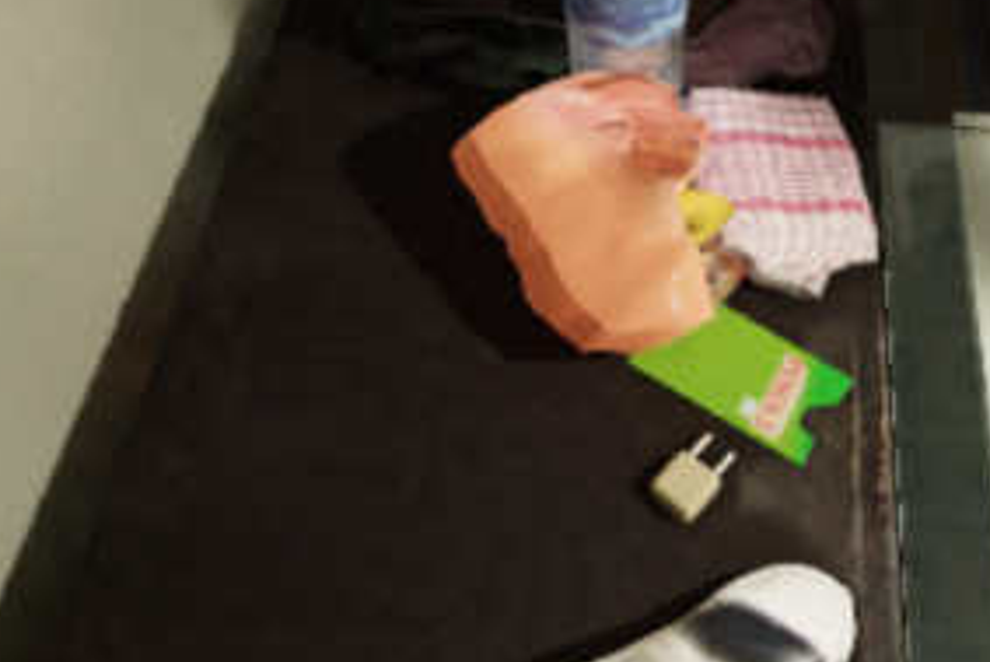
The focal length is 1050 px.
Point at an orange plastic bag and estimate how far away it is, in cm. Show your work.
Position in the image: (645, 250)
Edge pixels: (518, 263), (702, 162)
Apparent size = sqrt((702 - 518)^2 + (263 - 162)^2) = 210 px
True size: about 13.8 cm
Distance from the camera = focal length * true size / apparent size = 1050 * 13.8 / 210 = 69.0 cm
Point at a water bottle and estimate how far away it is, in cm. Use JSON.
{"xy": [610, 5], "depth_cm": 66.6}
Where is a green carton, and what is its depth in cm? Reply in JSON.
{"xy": [767, 401], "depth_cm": 68.8}
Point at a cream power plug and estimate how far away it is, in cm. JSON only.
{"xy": [673, 492], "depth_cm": 64.1}
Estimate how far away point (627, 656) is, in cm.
55.7
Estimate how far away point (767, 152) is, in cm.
76.8
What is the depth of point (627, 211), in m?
0.67
